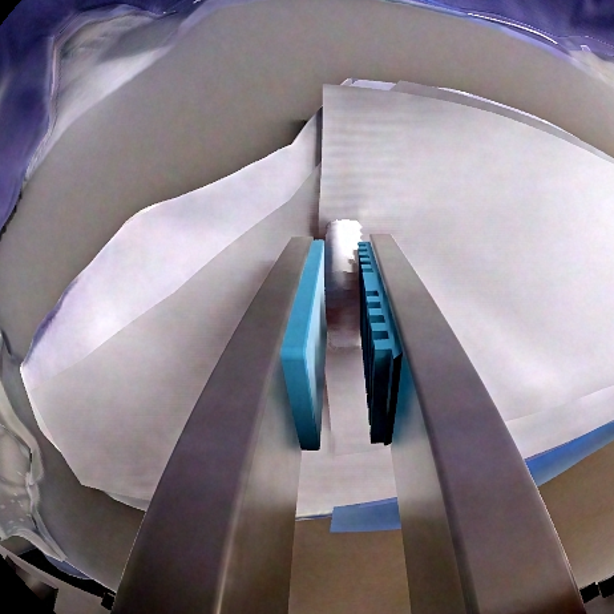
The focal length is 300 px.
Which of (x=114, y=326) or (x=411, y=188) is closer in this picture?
(x=411, y=188)

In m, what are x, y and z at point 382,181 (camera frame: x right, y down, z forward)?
(0.021, -0.037, 0.079)

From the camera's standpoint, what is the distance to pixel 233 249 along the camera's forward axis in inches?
3.53

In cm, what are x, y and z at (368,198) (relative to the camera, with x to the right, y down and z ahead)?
(1.7, -3.1, 8.0)

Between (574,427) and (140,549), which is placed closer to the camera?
(140,549)

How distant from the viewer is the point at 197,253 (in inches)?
3.66

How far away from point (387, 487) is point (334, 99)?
0.136 meters

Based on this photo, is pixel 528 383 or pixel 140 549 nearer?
pixel 140 549

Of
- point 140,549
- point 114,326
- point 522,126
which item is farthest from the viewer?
point 114,326

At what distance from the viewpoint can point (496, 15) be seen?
2.86 inches

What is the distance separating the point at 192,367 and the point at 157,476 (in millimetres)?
60

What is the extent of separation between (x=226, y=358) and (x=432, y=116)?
0.093 meters

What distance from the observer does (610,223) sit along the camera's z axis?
0.228ft

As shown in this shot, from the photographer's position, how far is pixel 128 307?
0.099 metres

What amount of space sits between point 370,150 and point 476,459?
3.35 inches

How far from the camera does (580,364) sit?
0.256ft

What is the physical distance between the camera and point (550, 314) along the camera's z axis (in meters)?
0.078

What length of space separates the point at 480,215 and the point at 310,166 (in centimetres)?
5.6

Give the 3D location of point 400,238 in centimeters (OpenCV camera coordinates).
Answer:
(2.6, -1.9, 8.0)

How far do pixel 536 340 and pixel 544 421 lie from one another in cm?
3.7

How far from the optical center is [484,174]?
3.00 inches

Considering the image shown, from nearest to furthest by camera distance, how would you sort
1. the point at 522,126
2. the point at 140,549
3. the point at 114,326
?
the point at 140,549, the point at 522,126, the point at 114,326

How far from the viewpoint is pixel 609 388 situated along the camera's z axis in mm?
78
